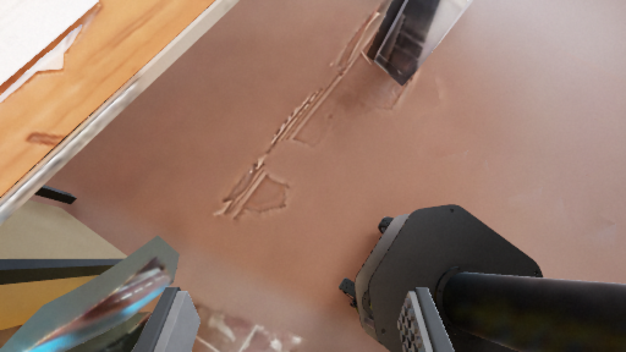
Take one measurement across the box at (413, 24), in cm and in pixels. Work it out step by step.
Physical size ≈ 19.3 cm
Endpoints: (401, 14), (437, 43)
Size in the image = √((437 - 401)² + (43 - 14)²) = 46 px
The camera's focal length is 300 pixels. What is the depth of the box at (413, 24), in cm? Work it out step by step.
Distance = focal length · physical size / size in the image = 300 · 19.3 / 46 = 125.9 cm
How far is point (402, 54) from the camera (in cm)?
134.7
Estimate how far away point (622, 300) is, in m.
0.430
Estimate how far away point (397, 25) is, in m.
1.259
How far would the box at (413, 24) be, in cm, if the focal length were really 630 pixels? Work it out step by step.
Distance = focal length · physical size / size in the image = 630 · 19.3 / 46 = 264.3 cm
